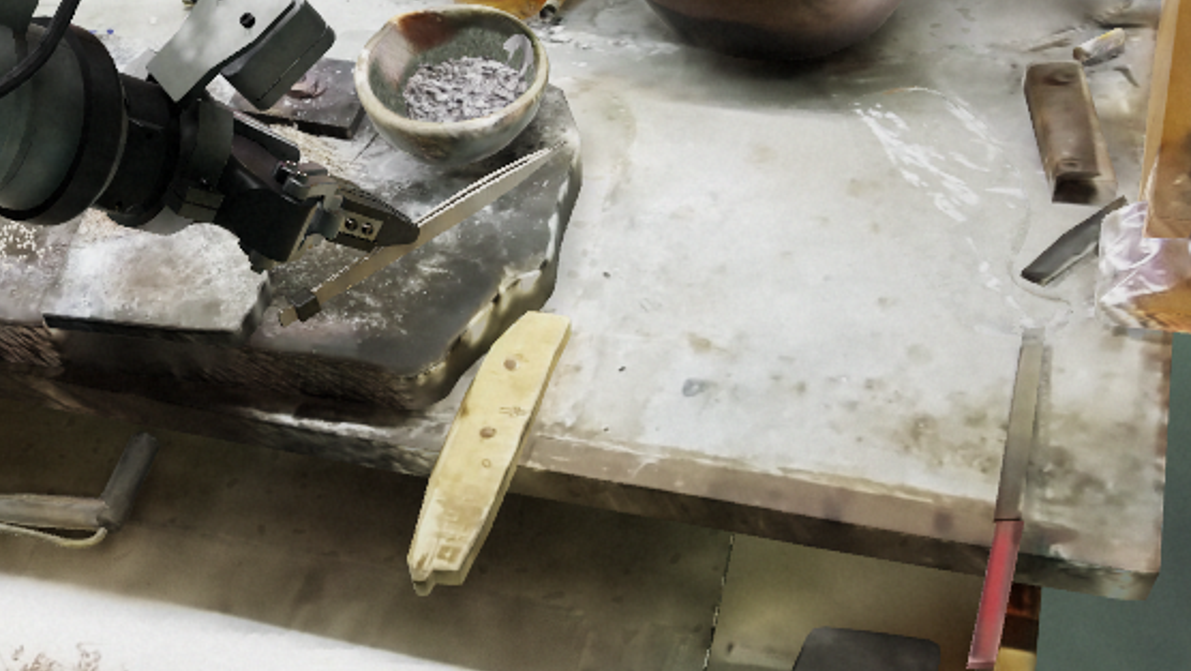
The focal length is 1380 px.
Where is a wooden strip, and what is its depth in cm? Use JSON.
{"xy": [463, 522], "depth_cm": 61.6}
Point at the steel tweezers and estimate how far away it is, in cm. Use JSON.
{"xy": [468, 200], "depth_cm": 65.0}
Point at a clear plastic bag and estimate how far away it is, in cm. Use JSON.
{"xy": [1187, 303], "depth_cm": 65.4}
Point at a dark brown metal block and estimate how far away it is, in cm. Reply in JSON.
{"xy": [1072, 157], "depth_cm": 72.0}
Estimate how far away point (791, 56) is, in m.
0.803
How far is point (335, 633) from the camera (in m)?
0.732
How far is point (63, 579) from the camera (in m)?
0.757
